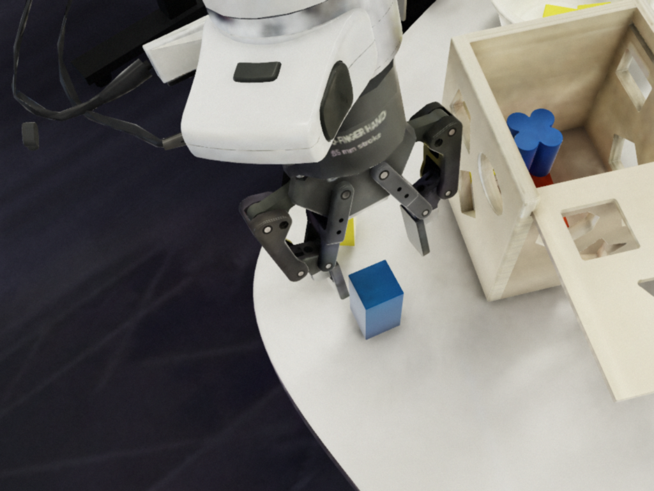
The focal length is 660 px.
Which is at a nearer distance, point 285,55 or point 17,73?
point 285,55

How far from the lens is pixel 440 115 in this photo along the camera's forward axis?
39.4 centimetres

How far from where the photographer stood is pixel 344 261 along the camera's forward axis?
1.749 ft

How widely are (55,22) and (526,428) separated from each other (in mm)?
1738

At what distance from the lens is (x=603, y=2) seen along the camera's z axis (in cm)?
63.9

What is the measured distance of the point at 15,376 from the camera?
4.258 ft

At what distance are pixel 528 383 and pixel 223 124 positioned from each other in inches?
12.44

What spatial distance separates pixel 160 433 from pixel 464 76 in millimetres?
998

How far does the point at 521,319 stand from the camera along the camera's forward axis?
1.641 feet

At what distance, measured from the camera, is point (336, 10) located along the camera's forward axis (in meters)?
0.274

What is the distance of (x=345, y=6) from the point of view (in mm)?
275

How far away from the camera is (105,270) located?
1.401m

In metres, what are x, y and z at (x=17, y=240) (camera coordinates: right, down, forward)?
(-0.682, -0.012, 1.450)

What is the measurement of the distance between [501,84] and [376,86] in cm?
20.9

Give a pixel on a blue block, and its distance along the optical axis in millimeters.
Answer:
(379, 300), 451 millimeters

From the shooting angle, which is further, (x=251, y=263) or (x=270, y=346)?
(x=251, y=263)

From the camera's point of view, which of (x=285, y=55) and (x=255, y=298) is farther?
(x=255, y=298)

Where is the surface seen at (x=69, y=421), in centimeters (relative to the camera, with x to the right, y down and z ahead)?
(-48.8, 33.4, 124.8)
